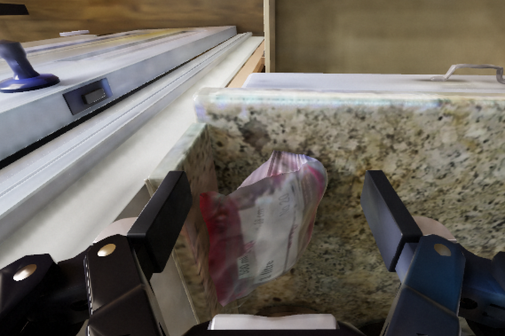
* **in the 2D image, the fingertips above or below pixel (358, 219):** Above
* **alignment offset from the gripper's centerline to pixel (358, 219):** Right: 11.8 centimeters / down: 19.1 centimeters
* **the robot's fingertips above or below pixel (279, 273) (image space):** Above
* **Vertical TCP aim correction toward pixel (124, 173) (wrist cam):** Down
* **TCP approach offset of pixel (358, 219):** 13.9 centimeters
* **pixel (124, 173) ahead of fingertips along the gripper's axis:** 5.5 centimeters
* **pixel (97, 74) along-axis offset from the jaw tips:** 20.8 centimeters
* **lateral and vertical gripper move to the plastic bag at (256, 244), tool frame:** Left: 2.3 centimeters / down: 14.3 centimeters
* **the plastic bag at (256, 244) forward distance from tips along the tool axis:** 6.1 centimeters
